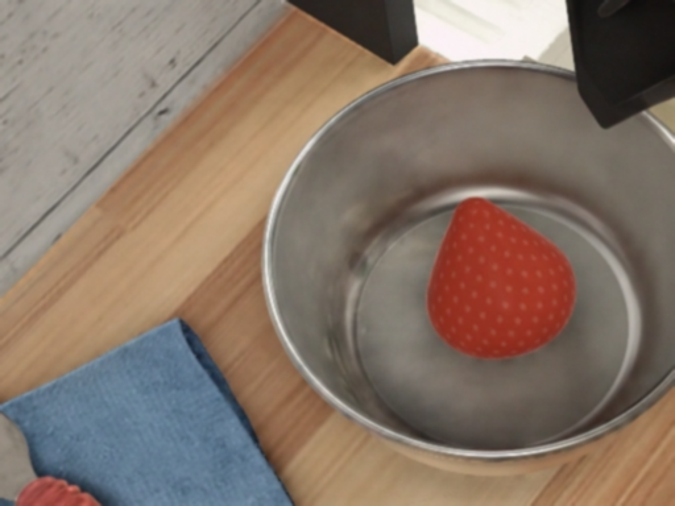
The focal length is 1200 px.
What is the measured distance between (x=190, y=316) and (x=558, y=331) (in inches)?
4.49

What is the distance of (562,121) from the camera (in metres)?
0.35

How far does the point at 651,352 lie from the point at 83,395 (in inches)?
6.46

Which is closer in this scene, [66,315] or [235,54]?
[66,315]

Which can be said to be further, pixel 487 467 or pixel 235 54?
pixel 235 54

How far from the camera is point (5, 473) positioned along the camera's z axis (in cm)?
34.1

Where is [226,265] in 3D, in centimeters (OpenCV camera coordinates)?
(-3.5, 0.4, 37.7)

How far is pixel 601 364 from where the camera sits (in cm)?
34.2

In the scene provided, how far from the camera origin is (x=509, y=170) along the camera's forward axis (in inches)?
14.55

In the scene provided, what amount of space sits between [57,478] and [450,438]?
0.11 m

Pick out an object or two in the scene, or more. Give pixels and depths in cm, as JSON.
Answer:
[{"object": "red strawberry", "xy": [498, 295], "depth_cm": 31.7}]

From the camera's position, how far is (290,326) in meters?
0.32

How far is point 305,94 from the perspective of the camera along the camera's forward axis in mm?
405

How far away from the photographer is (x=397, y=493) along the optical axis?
1.095 feet

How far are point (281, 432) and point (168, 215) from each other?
86 mm

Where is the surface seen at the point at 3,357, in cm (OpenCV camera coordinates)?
(-10.3, 3.2, 37.2)

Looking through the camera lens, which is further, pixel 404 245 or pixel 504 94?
pixel 404 245

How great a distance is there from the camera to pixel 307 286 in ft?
1.14
